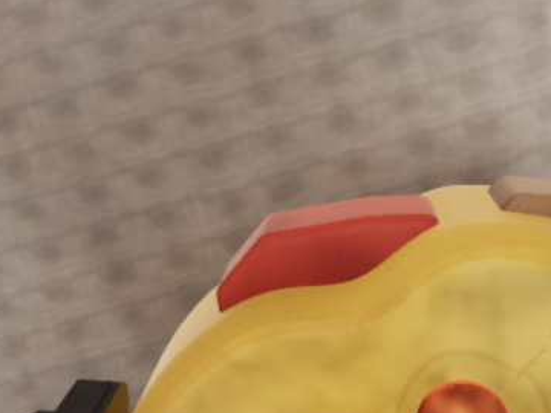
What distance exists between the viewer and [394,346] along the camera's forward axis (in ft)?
0.407

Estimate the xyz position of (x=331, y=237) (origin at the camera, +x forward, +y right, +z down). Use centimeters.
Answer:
(13.1, 0.7, 0.4)

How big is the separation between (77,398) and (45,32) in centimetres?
6.9

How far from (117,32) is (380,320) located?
0.080m

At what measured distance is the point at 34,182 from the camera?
18.5 cm

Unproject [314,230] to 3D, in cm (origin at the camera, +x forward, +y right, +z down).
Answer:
(13.1, 0.5, 0.3)

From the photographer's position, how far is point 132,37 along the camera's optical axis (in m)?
0.178

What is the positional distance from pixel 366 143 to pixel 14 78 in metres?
0.062

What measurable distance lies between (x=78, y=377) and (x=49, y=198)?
0.034 meters

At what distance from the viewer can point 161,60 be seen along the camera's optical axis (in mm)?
179

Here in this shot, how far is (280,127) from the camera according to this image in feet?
0.588

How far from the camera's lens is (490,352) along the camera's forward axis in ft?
0.405

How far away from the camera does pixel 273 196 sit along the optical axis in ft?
0.597

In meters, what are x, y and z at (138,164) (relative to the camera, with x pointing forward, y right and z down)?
(0.183, -0.024, -0.007)

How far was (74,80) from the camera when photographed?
0.180 metres

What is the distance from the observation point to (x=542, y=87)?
6.88 inches
